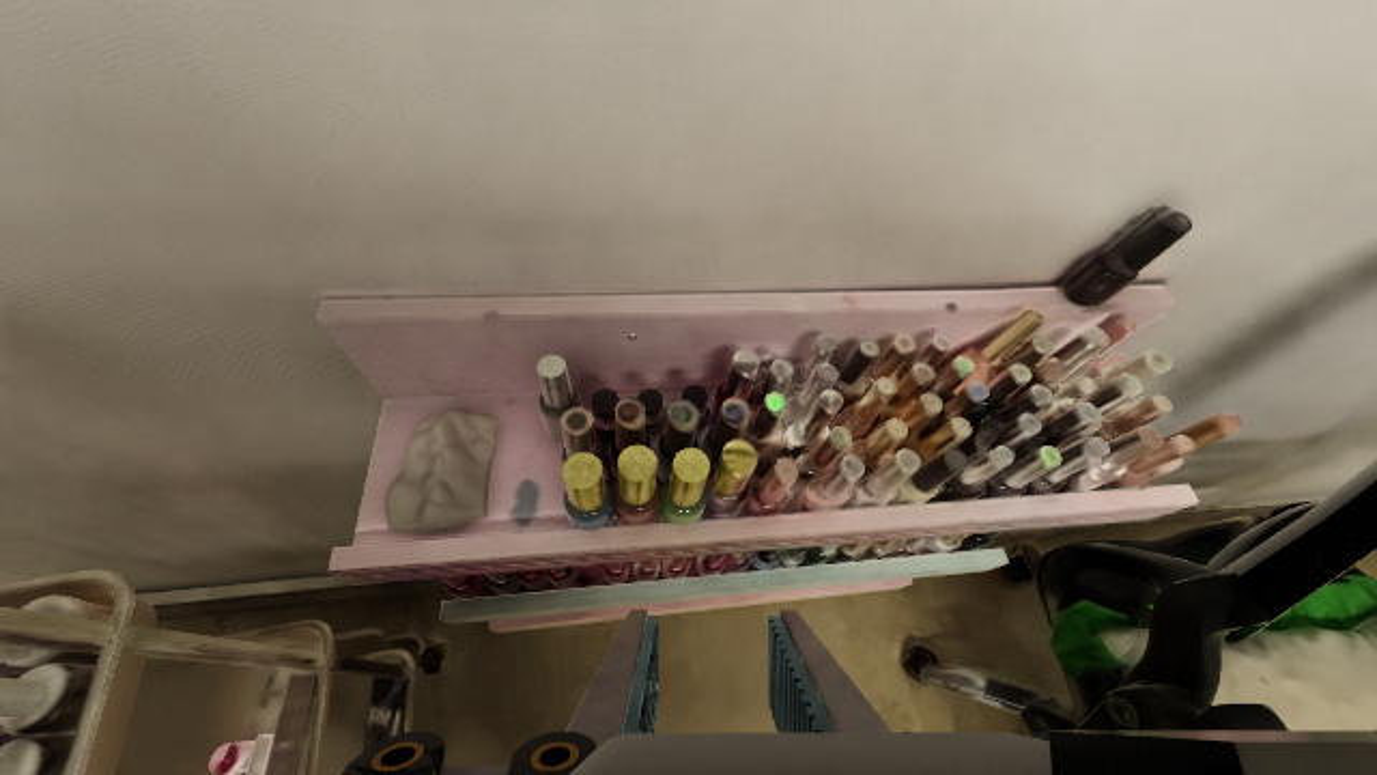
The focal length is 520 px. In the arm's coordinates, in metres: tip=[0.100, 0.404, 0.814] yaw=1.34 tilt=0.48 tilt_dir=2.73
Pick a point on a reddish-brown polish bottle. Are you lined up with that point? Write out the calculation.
Reddish-brown polish bottle: pixel (650, 506)
Spot straight below the gripper: (643, 692)
Gap right in the picture ≈ -0.014 m
Gap up in the picture ≈ 0.087 m
Picture right, in the arm's axes = (cos(yaw), sin(yaw)) = (cos(1.34), sin(1.34)) = (0.229, 0.973)
Picture up, in the arm's axes = (-sin(yaw), cos(yaw)) = (-0.973, 0.229)
Move = gap right × picture right + gap up × picture up = -0.014 × (0.229, 0.973) + 0.087 × (-0.973, 0.229) = (-0.088, 0.006) m
Target = tip + move = (0.100, 0.404) + (-0.088, 0.006) = (0.012, 0.410) m
Distance to move = √((-0.088)² + 0.006²) = 0.088 m
Lined up (within 0.02 m)? 0.088 ≥ 0.02, so no
